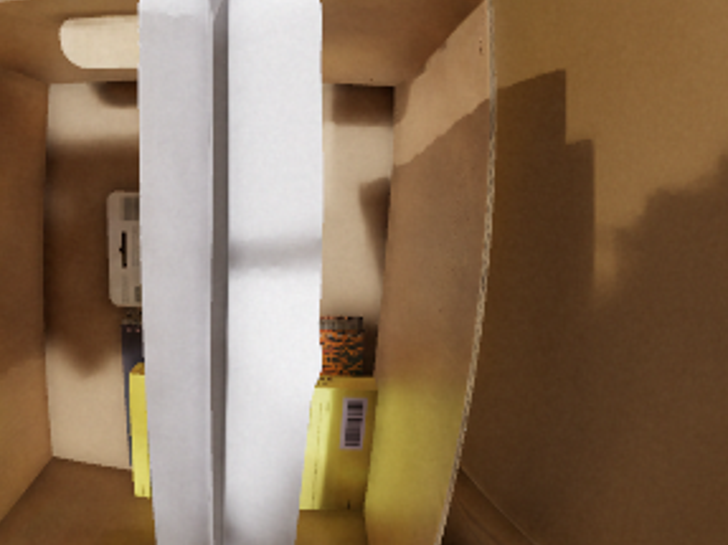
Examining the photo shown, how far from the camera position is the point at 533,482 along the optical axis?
365 millimetres

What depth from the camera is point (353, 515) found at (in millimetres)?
481

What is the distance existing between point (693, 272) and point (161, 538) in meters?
0.26

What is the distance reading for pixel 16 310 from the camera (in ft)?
1.34

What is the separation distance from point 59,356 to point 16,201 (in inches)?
6.42

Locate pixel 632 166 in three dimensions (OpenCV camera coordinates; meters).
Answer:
(0.156, -0.054, 0.297)

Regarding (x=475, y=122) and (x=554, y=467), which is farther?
(x=554, y=467)

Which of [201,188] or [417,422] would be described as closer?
[201,188]

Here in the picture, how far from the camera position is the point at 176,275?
0.286ft

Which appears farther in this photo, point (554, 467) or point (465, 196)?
point (554, 467)

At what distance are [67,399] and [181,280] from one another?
48.7 centimetres

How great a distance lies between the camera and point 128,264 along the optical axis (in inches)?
17.68

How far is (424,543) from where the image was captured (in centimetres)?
28.2

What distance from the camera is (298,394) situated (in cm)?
8.8

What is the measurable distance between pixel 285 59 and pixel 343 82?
0.39 meters

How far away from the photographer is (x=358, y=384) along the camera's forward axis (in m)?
0.48

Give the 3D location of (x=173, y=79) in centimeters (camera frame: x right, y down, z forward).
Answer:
(-3.1, -3.2, 8.5)
